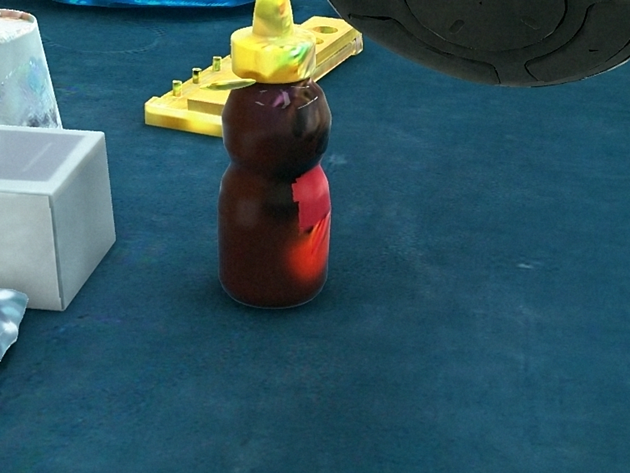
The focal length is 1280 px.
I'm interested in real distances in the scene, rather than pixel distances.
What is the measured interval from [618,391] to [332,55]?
46.7 cm

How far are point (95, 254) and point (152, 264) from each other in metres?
0.030

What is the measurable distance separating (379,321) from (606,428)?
126 millimetres

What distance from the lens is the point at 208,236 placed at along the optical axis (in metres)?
0.693

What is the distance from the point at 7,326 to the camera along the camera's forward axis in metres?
0.562

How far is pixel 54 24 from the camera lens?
1069mm

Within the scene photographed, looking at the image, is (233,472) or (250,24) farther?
(250,24)

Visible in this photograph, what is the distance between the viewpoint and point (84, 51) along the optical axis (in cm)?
100.0

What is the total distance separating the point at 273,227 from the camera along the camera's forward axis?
59.3 centimetres

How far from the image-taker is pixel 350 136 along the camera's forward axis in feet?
2.749

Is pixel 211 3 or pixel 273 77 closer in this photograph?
pixel 273 77

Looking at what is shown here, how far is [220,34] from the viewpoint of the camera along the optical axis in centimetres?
105.2

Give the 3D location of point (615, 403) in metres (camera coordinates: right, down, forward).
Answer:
(0.128, 0.071, 0.547)

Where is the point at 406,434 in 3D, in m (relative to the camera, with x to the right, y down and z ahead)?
(0.037, 0.081, 0.522)

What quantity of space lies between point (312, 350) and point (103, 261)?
0.458ft

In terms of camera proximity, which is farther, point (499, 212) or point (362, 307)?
point (499, 212)

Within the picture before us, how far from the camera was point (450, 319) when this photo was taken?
2.012ft
